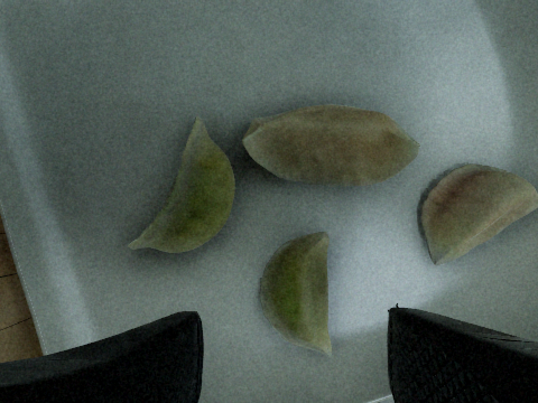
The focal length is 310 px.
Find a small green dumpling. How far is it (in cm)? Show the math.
Location: (295, 296)
Edge pixels: (294, 238), (296, 345)
Size in pixels = √((296 - 294)² + (345 - 238)²) = 107 px
Real size ≈ 4.4 cm
Distance = focal length · real size / size in pixels = 310 · 4.4 / 107 = 12.7 cm
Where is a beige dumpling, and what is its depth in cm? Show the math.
Location: (456, 228)
Edge pixels: (450, 172), (493, 237)
Size in pixels = √((493 - 450)² + (237 - 172)²) = 78 px
Real size ≈ 3.1 cm
Distance = focal length · real size / size in pixels = 310 · 3.1 / 78 = 12.3 cm
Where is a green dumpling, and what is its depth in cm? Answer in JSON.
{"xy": [202, 175], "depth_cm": 11.1}
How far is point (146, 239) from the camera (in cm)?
11.1
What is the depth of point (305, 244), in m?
0.130
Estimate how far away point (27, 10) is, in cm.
13.3
